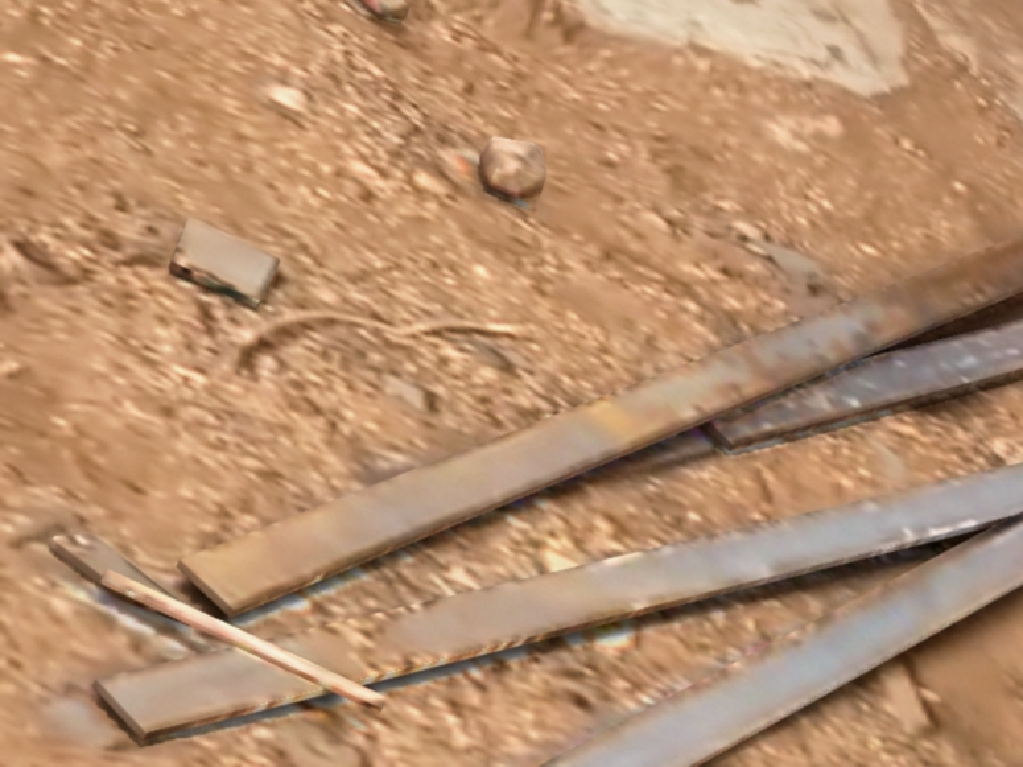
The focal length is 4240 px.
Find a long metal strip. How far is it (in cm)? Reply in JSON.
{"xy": [321, 532], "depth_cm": 103.8}
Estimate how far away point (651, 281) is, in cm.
125.2
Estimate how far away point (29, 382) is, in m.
1.06
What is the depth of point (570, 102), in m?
1.33
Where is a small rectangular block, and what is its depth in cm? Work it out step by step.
Location: (236, 272)
Edge pixels: (178, 242), (269, 283)
Size in pixels = sqrt((269 - 178)^2 + (283 - 242)^2) = 100 px
Real size: about 2.7 cm
Distance from the camera = focal length * real size / size in pixels = 4240 * 2.7 / 100 = 114.5 cm
